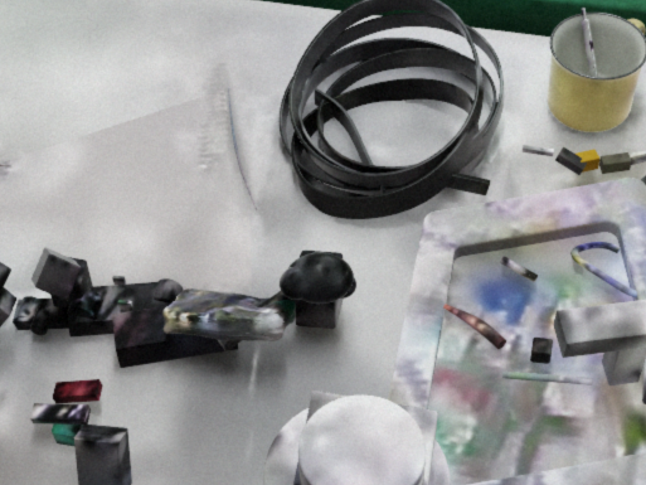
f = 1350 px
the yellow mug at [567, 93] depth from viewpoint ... 1.36 meters
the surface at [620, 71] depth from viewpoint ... 1.41 meters
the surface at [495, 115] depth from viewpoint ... 1.34 meters
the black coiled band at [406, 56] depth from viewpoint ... 1.44 meters
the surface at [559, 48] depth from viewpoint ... 1.38 meters
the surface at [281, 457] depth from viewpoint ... 1.12 meters
